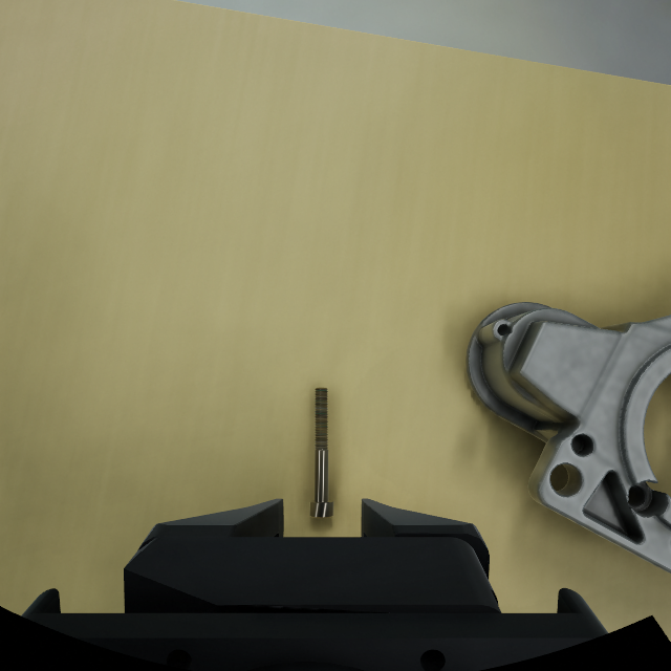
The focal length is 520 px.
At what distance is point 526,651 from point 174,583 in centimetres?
6.3

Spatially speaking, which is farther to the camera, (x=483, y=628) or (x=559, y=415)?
(x=559, y=415)

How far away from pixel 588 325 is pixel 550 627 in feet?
0.428

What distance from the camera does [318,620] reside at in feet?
0.282

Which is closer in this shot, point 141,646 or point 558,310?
point 141,646

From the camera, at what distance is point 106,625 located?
8.5 cm

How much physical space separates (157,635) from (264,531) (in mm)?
65

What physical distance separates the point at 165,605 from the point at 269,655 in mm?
27

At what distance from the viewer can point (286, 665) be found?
0.082m

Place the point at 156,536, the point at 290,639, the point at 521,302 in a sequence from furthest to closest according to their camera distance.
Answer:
the point at 521,302 → the point at 156,536 → the point at 290,639

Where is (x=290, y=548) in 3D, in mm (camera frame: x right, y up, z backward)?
(-9, -43, -106)

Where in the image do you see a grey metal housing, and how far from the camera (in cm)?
(569, 393), 17.8 cm

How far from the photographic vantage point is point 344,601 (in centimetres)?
9.2

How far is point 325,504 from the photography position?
0.649 ft

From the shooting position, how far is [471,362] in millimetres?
209

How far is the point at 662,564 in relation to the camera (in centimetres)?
17.0

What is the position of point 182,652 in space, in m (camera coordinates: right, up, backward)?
(-0.025, -0.053, -0.087)

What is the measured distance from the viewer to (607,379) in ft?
0.585
